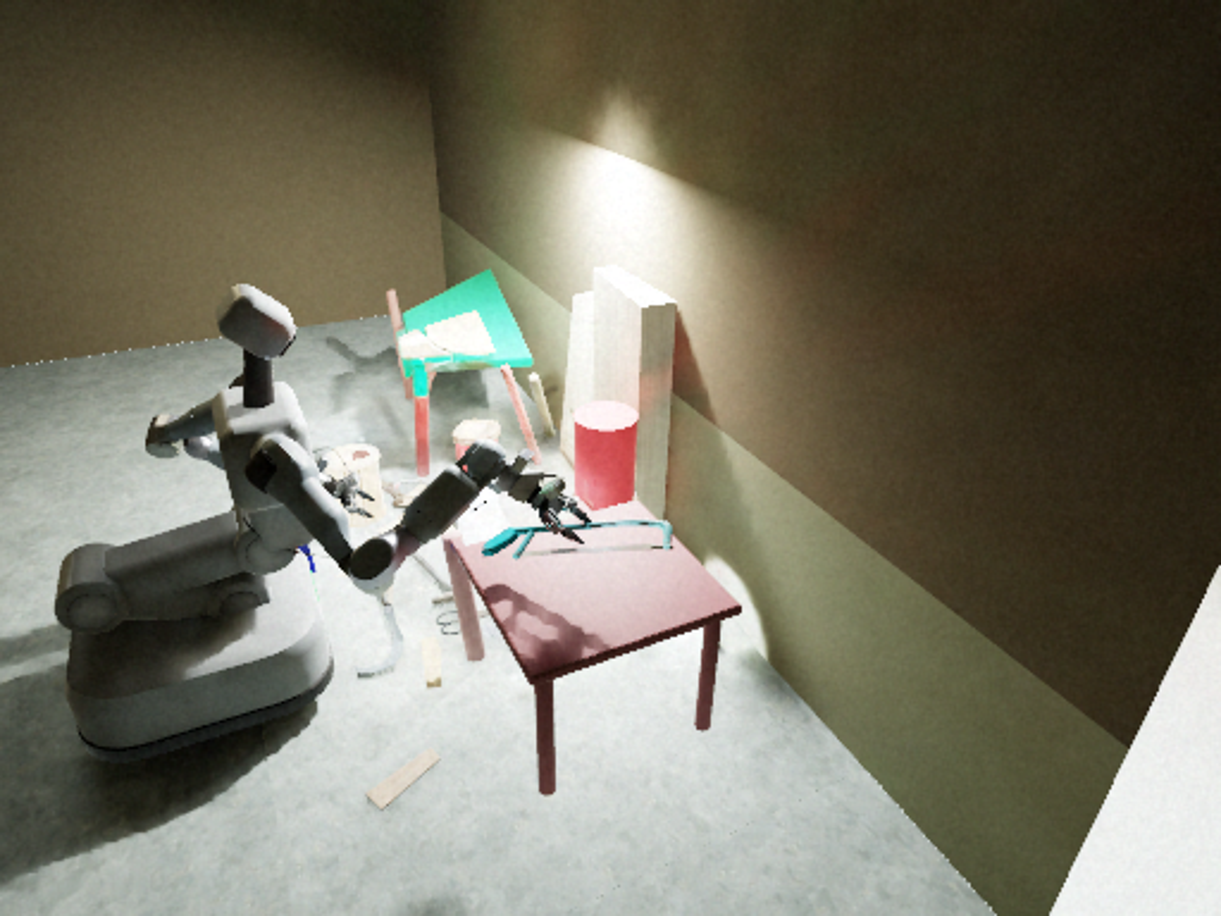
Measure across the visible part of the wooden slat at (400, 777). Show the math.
Actual size ≈ 18.3 cm
Endpoints: (374, 801), (433, 750)
Size in pixels = sqrt((433 - 374)^2 + (801 - 750)^2) = 78 px
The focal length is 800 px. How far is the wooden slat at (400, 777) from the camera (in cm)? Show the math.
Depth = focal length * actual size / size in pixels = 800 * 18.3 / 78 = 187.7 cm
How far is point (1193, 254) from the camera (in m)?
1.095
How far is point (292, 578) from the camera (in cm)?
221.0
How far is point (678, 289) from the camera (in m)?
2.389
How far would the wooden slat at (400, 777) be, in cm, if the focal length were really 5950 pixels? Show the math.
Depth = focal length * actual size / size in pixels = 5950 * 18.3 / 78 = 1396.0 cm
